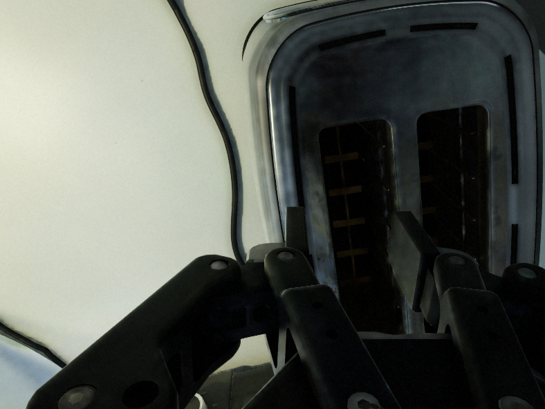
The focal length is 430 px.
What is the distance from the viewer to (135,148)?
396mm

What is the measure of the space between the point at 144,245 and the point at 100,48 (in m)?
0.18

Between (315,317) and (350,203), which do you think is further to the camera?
(350,203)

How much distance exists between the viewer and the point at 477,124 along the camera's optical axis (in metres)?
0.22

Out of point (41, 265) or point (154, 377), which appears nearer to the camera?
point (154, 377)

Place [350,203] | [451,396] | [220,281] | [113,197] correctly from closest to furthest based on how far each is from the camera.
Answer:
[451,396]
[220,281]
[350,203]
[113,197]

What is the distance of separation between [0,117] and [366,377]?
0.42 meters

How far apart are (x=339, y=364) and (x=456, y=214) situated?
0.24m

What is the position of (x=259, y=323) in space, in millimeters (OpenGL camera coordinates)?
(-3, -33, -122)

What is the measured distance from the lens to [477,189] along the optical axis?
0.24 metres

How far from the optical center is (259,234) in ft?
1.39

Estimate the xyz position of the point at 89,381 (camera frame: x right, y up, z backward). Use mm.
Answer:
(-32, -31, -81)

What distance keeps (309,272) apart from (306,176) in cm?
10.6

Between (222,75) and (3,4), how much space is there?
0.18 metres

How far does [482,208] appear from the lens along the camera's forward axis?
23.1cm

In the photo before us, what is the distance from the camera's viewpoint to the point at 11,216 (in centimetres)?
42.2

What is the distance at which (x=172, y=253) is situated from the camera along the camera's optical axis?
0.43m

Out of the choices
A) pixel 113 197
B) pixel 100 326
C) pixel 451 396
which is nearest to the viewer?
pixel 451 396

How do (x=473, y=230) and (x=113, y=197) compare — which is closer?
(x=473, y=230)

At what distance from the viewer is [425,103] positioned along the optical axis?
0.20 metres

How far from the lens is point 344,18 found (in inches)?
7.37

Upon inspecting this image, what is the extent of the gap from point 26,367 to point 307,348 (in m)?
0.48

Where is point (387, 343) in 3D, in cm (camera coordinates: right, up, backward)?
(2.6, -3.0, -9.4)
